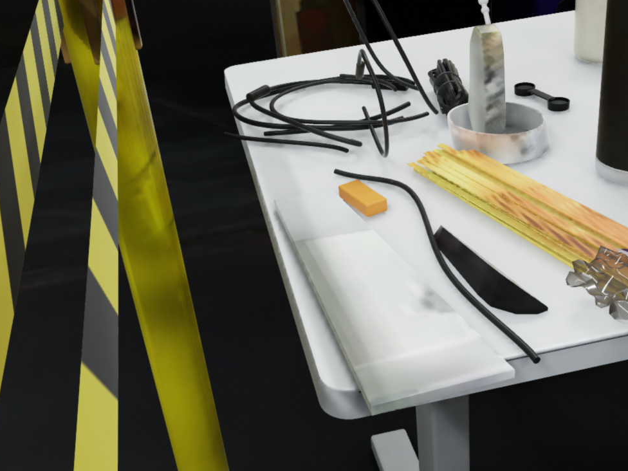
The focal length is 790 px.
Q: depth of the white rectangular sheet at 396,314
I need it in centimeters.
A: About 56 cm
Q: Verify: the shallow round dish at 509,127 has smaller depth from the camera than pixel 10,435. True or false?
A: True
Q: Depth check: which is nearer the camera, pixel 193,258 or the flat black strip at 510,297?
A: The flat black strip at 510,297
Q: How far does pixel 197,394 lie from the point of view of this shot (centimeters)?
A: About 91 cm
Q: which of pixel 274,297 and pixel 406,221 does the camera see from farther away
A: Pixel 274,297
Q: How much farther away does pixel 358,113 sit than pixel 366,172 (centimeters)?
A: About 15 cm
Q: Let me check the distance from pixel 193,258 to the white rectangular sheet at 396,314. I need it in centimeters.
A: About 173 cm
Q: How far is the flat black strip at 510,297 to the shallow round dish at 509,127 (centimeters)?
A: About 34 cm
